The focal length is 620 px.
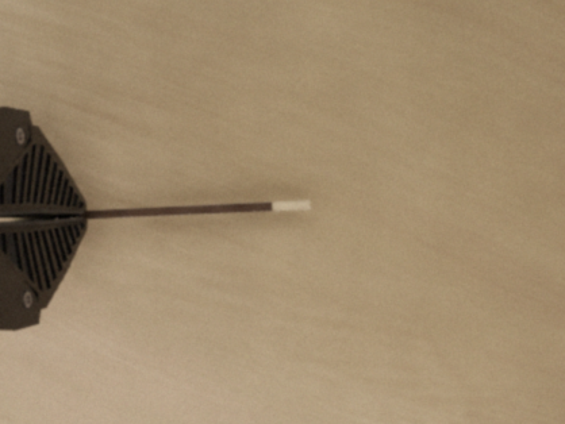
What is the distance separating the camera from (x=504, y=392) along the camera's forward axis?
0.216 metres

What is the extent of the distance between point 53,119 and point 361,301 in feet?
0.457

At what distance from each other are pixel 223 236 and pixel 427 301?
79 mm

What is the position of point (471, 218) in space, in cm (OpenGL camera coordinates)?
(6.9, -0.2, -21.8)

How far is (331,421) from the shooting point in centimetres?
22.2

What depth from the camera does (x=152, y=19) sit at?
0.230 metres

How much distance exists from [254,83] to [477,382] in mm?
139

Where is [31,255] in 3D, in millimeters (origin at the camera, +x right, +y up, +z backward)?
(-70, -12, -162)

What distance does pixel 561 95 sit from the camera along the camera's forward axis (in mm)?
215

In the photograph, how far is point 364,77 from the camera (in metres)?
0.222

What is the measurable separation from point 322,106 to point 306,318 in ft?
0.255

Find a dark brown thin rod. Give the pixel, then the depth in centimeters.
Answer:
[225, 208], 19.9 centimeters

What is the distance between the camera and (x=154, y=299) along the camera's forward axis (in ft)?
0.751

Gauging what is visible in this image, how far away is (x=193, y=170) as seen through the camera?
22.8 centimetres

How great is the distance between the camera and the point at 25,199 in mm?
160
